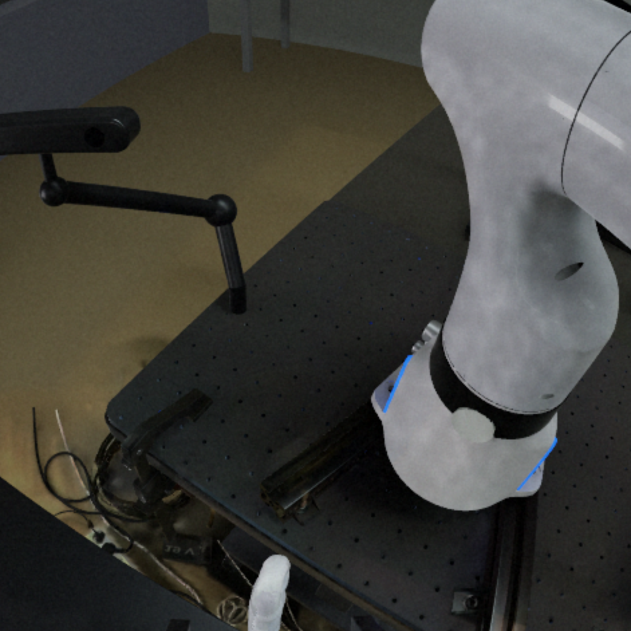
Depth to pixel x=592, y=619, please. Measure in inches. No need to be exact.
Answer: 16 inches
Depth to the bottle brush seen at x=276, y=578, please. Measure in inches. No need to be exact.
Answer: 6 inches
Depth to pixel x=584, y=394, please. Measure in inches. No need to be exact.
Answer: 23 inches
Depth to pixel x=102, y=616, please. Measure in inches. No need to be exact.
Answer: 16 inches
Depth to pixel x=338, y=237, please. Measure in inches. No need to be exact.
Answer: 30 inches
